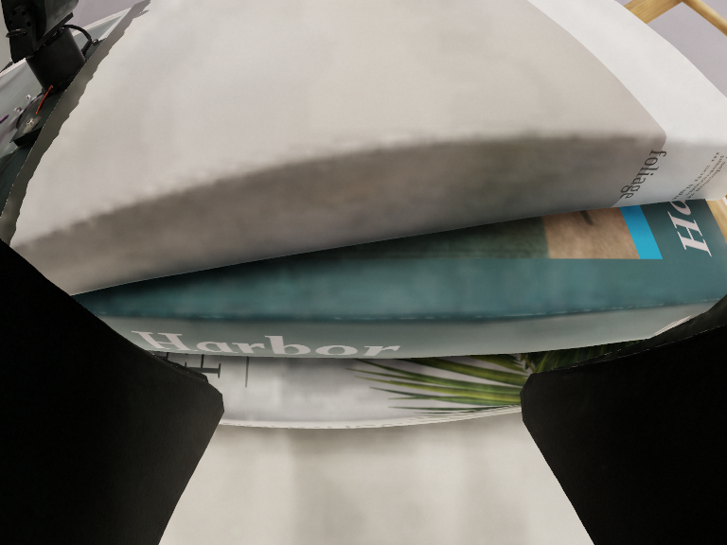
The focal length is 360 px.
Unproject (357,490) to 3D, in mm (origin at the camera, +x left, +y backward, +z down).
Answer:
(2, -127, 89)

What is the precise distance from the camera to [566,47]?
8.3 centimetres

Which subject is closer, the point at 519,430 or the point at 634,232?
the point at 634,232

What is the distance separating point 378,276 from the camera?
0.284 ft

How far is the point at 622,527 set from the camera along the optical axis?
1.60 inches

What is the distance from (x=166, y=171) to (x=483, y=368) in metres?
0.107

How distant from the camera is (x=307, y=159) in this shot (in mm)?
61

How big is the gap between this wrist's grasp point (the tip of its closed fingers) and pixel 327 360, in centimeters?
3.1

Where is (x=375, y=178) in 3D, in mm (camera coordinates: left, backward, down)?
(-2, -67, -18)

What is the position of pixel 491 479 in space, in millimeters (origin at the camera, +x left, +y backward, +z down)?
(-54, -126, 87)

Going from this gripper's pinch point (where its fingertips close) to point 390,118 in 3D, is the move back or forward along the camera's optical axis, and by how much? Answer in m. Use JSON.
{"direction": "back", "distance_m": 0.024}

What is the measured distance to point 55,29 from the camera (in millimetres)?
217

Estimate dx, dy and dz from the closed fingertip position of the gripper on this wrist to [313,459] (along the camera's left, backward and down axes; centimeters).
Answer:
(2.5, -4.5, 5.2)

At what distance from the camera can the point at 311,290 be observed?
0.085 meters

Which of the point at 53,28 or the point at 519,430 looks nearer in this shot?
the point at 519,430

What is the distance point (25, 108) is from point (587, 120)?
23.01 inches

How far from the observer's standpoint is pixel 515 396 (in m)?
0.107

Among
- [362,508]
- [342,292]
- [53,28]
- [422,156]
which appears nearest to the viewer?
[422,156]

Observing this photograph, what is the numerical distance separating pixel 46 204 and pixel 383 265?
87mm

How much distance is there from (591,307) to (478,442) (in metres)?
0.083

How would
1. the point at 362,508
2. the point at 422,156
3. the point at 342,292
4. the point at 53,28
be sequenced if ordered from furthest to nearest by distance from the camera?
the point at 53,28, the point at 362,508, the point at 342,292, the point at 422,156

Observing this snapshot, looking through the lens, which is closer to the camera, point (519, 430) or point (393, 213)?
point (393, 213)

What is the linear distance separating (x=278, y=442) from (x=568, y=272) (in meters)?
0.126

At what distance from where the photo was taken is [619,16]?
11.0 cm

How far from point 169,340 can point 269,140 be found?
70 millimetres

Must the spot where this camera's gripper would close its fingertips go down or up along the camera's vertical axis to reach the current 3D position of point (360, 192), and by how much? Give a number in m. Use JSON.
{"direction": "up", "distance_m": 0.041}

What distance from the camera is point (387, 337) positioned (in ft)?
0.294
